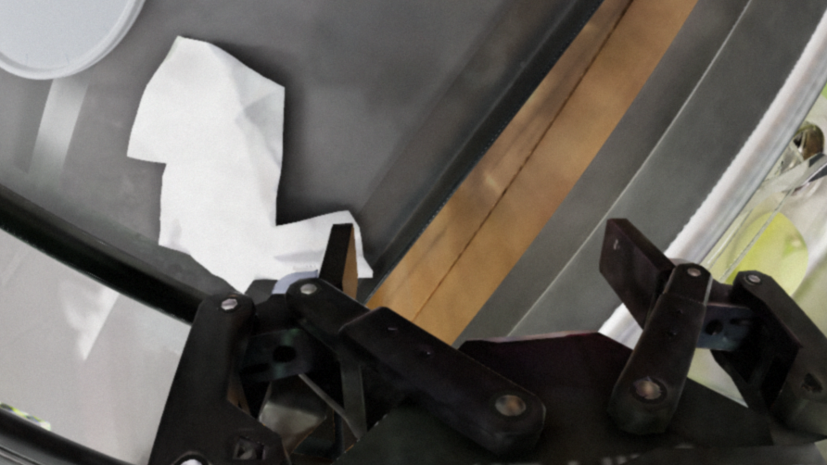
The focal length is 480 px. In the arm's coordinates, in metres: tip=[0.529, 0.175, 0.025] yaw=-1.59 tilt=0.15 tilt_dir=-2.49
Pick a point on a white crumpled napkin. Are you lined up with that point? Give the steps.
White crumpled napkin: at (200, 113)
Where the gripper would land: (435, 140)
Gap right in the picture ≈ -0.107 m
Gap up in the picture ≈ 0.033 m
Picture right, in the arm's axes = (cos(yaw), sin(yaw)) = (cos(-1.59), sin(-1.59)) = (-0.019, -1.000)
Picture up, in the arm's axes = (-sin(yaw), cos(yaw)) = (1.000, -0.019)
Move = gap right * picture right + gap up * picture up = -0.107 * (-0.019, -1.000) + 0.033 * (1.000, -0.019) = (0.035, 0.106) m
Goal = tip + move = (0.529, 0.175) + (0.035, 0.106) = (0.564, 0.281) m
Length of the move = sqrt(0.035^2 + 0.106^2) = 0.112 m
Lined up (within 0.02 m)? 0.112 >= 0.02, so no
